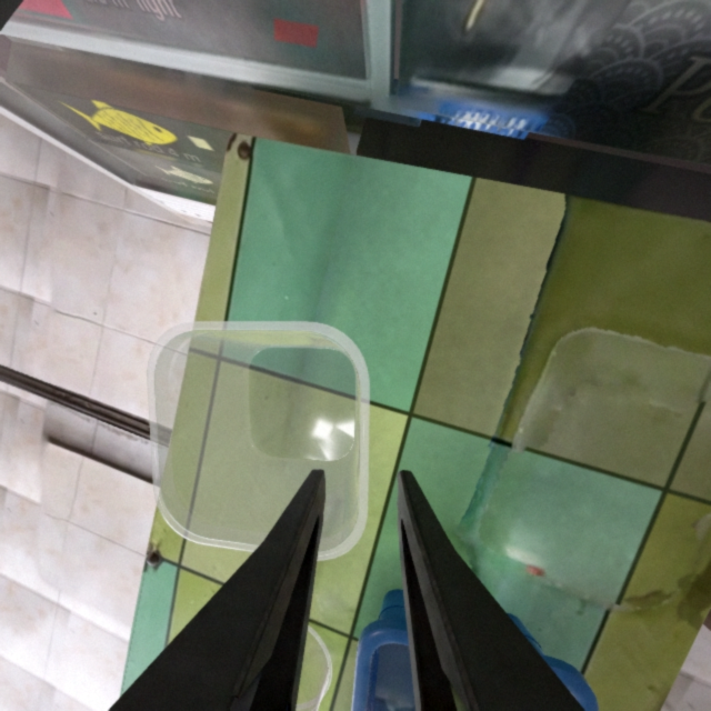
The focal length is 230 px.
tool-frame planar fingertip move to the point at (390, 661) (metres; count right and down as positive)	(0.030, 0.268)
tool tip to the point at (392, 594) along axis (metres)	0.031
sideways and up-down gripper shift to the point at (392, 594) (metres; count right and down as positive)	(0.030, 0.199)
lateral correction for the point at (534, 642)	right
